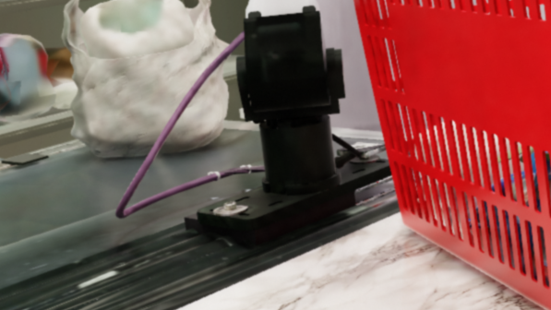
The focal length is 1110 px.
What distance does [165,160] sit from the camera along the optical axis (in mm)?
1265

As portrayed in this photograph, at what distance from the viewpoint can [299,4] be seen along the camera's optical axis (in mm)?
934

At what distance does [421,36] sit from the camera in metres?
0.749

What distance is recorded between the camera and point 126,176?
120.7cm

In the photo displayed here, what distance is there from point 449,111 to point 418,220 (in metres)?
0.134

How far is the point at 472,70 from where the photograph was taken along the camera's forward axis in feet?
2.252

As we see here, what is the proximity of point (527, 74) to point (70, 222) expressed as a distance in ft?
1.799

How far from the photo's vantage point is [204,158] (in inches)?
49.41

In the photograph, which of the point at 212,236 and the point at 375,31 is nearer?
the point at 375,31

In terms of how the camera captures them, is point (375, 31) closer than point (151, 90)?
Yes

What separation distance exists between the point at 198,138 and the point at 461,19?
0.645 meters

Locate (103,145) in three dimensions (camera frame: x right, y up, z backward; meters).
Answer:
(-0.199, 0.011, -1.296)

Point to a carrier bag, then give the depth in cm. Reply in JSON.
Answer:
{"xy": [137, 57], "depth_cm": 127.0}

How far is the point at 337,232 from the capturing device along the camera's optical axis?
90.8 centimetres

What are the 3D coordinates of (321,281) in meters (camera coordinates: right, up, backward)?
(0.033, -0.091, -0.790)

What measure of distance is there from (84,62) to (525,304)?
73.2cm

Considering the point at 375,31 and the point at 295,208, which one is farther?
the point at 295,208

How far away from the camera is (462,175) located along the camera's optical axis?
2.544 ft
